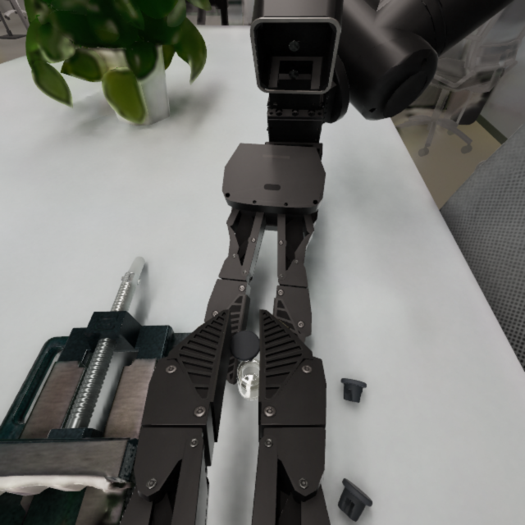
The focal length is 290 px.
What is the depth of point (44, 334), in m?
0.259
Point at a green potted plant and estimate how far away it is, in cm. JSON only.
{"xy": [122, 34], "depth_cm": 46.8}
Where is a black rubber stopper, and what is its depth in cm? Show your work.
Location: (250, 340)
Opposite edges: (244, 330), (244, 360)
Span in the image = 360 - 330 = 30 px
Physical span: about 1.8 cm
Depth = focal length * physical span / span in the image = 290 * 1.8 / 30 = 17.4 cm
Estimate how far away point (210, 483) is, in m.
0.185
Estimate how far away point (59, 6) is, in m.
0.434
